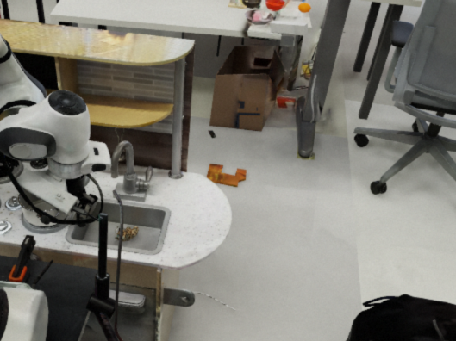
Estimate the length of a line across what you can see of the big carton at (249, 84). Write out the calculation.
Real size ≈ 46.3 cm
Edge pixels: (244, 129), (254, 45)
Size in pixels = √((254 − 244)² + (129 − 45)²) = 85 px
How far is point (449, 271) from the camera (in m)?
2.15
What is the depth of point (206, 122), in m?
2.87
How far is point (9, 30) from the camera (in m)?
1.34
